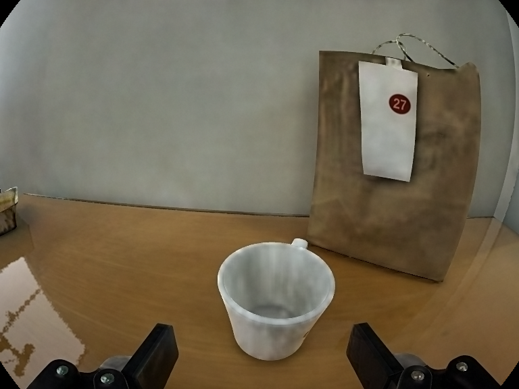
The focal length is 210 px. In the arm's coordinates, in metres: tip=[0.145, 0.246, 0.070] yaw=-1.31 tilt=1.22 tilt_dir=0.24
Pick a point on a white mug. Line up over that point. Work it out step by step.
White mug: pixel (282, 306)
Spot straight below the gripper: (256, 386)
Gap right in the image: about 0.028 m
Gap up in the image: about 0.093 m
Image right, in the arm's axes = (cos(yaw), sin(yaw)) = (cos(-1.31), sin(-1.31)) = (0.258, -0.966)
Image up, in the arm's axes = (-sin(yaw), cos(yaw)) = (0.966, 0.258)
Move = gap right * image right + gap up * image up = 0.028 * (0.258, -0.966) + 0.093 * (0.966, 0.258) = (0.097, -0.003) m
Target = tip + move = (0.145, 0.246) + (0.097, -0.003) = (0.242, 0.243) m
Length of the move = sqrt(0.097^2 + (-0.003)^2) = 0.097 m
Lined up to begin with (within 0.02 m)? 0.097 >= 0.02, so no
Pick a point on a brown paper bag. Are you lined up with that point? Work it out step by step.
Brown paper bag: pixel (392, 161)
Spot straight below the gripper: (256, 386)
Gap right in the image: about 0.168 m
Gap up in the image: about 0.172 m
Image right, in the arm's axes = (cos(yaw), sin(yaw)) = (cos(-1.31), sin(-1.31)) = (0.258, -0.966)
Image up, in the arm's axes = (-sin(yaw), cos(yaw)) = (0.966, 0.258)
Move = gap right * image right + gap up * image up = 0.168 * (0.258, -0.966) + 0.172 * (0.966, 0.258) = (0.209, -0.118) m
Target = tip + move = (0.145, 0.246) + (0.209, -0.118) = (0.354, 0.128) m
Length of the move = sqrt(0.209^2 + (-0.118)^2) = 0.240 m
Lined up (within 0.02 m)? 0.240 >= 0.02, so no
